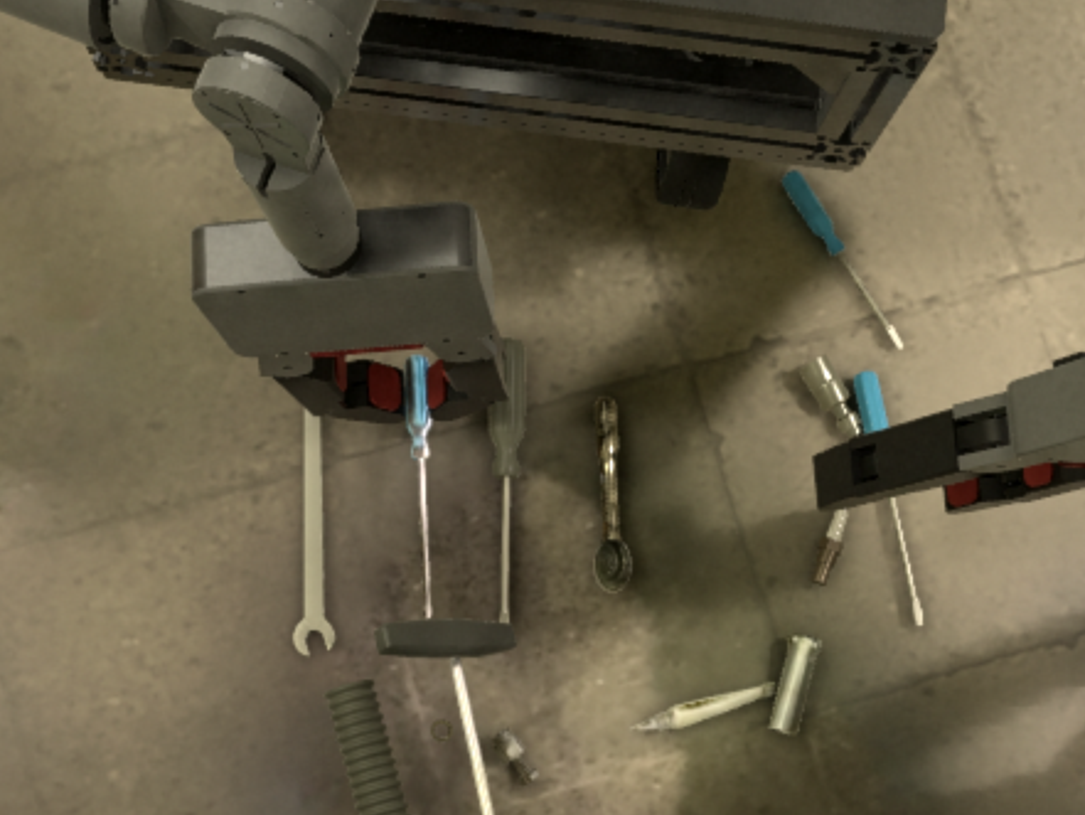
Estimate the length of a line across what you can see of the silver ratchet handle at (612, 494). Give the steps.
Actual size ≈ 15.5 cm
Edges: (612, 401), (612, 593)
Size in the image = 593 - 401 = 192 px
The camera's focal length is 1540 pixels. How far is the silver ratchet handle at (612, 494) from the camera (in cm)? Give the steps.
Depth = focal length × actual size / size in the image = 1540 × 15.5 / 192 = 124.3 cm
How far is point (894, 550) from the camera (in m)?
1.25
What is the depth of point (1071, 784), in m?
1.23
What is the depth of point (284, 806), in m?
1.20
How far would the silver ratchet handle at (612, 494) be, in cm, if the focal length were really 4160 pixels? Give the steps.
Depth = focal length × actual size / size in the image = 4160 × 15.5 / 192 = 335.8 cm
